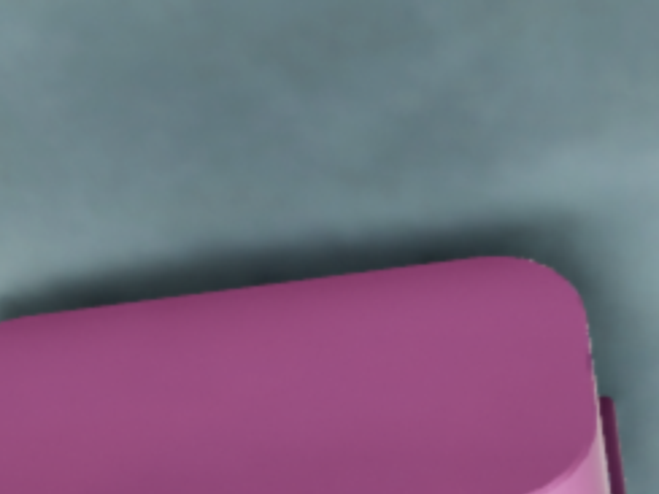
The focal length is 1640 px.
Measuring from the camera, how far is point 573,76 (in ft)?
0.437

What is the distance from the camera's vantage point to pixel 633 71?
0.133m

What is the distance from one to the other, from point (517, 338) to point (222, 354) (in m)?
0.026

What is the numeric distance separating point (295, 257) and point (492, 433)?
0.028 metres

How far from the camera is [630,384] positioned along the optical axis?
158 millimetres

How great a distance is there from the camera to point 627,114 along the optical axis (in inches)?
5.34

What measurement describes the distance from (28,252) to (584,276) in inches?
1.98

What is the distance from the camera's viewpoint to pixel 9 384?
145 mm

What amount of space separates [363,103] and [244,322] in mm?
23

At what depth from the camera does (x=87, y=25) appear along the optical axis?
13.1 centimetres

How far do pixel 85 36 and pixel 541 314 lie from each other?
44 mm

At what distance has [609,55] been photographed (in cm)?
13.2

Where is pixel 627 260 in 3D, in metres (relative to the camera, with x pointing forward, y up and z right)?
(0.147, -0.001, 0.027)

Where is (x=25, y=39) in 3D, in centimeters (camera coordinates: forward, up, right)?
(13.2, 1.6, -2.4)

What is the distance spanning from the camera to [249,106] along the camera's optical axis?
0.447 ft

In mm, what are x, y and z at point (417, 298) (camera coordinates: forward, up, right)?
(143, -4, 8)

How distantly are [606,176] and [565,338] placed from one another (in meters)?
0.015

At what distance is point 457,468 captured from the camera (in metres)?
0.128
